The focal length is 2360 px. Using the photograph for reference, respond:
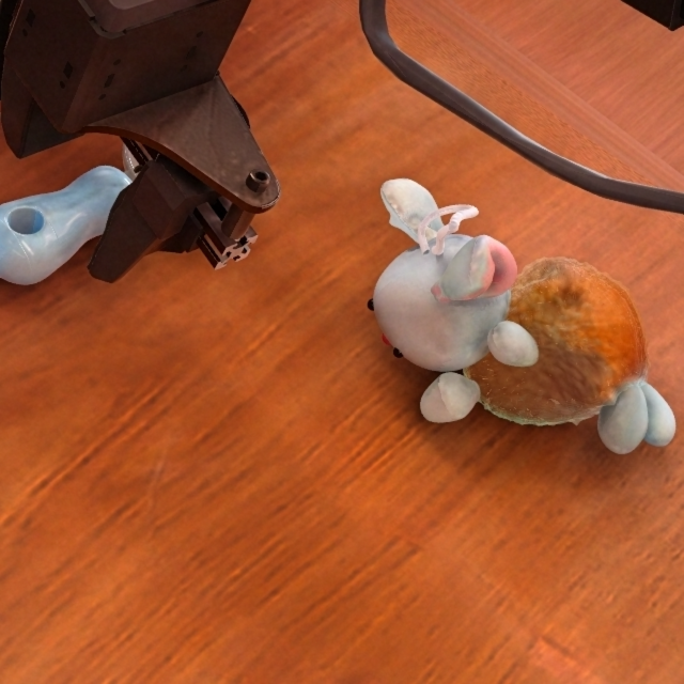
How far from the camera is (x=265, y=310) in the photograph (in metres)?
0.647

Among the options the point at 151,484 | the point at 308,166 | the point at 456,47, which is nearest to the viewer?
the point at 151,484

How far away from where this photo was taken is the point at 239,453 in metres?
0.614

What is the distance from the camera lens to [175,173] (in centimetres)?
57.1

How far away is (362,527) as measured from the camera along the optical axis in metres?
0.609

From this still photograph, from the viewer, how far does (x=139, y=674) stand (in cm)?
56.4

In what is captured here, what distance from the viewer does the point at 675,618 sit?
2.020ft

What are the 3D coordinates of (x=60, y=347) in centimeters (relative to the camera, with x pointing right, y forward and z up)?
(-7.4, 62.1, -0.2)

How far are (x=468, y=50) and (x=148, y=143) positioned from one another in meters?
0.200

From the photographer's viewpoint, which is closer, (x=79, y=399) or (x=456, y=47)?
(x=79, y=399)

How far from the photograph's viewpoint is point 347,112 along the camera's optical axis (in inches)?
27.73

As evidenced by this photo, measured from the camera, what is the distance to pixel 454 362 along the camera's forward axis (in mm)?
621

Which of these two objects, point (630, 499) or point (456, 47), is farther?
point (456, 47)

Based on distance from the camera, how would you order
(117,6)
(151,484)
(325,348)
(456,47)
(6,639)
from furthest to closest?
(456,47) > (325,348) > (151,484) > (6,639) > (117,6)

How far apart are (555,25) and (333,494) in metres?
0.211

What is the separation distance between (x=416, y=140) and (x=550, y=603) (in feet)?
0.532

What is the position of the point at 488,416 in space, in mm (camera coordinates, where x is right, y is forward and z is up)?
(40, 643, -20)

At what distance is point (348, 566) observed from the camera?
1.968 feet

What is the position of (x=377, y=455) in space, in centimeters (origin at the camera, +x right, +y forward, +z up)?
(0.9, 62.5, -3.0)

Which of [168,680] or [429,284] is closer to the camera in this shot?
[168,680]

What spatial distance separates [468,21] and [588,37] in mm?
40

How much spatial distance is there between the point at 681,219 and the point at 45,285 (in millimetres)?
199

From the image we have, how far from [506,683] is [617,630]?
3.7 centimetres
